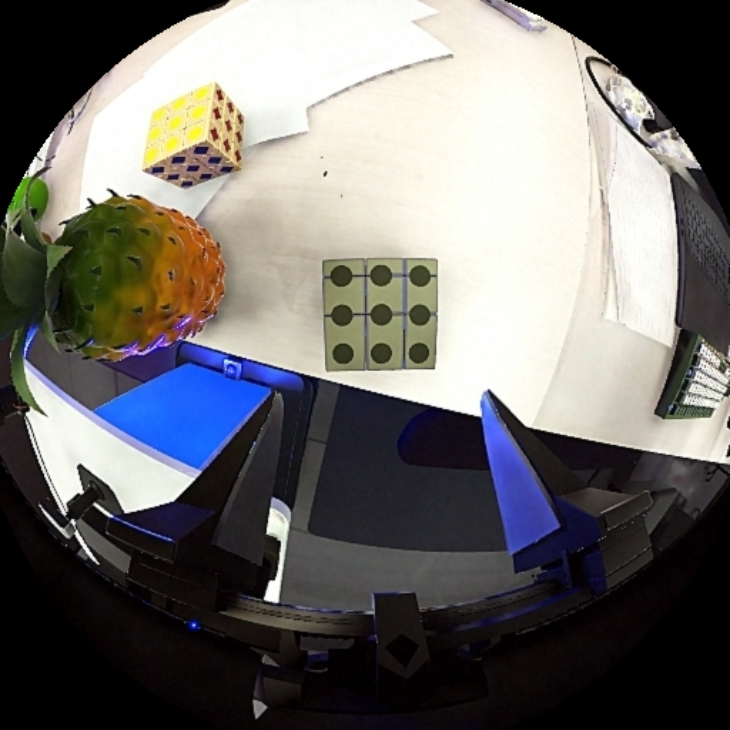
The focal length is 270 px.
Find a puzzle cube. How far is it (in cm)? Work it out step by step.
Position in the image: (402, 312)
Edges: (324, 315), (437, 315)
Apparent size = 437 - 324 = 113 px
Real size ~ 5.7 cm
Depth = focal length * real size / apparent size = 270 * 5.7 / 113 = 13.6 cm
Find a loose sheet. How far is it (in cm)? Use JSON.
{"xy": [364, 70], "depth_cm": 12.7}
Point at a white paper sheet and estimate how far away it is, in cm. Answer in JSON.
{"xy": [327, 64], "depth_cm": 12.4}
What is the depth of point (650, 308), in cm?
17.5
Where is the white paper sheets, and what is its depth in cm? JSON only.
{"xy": [642, 284], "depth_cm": 16.9}
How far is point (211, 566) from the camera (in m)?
0.05
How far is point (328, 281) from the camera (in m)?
0.13
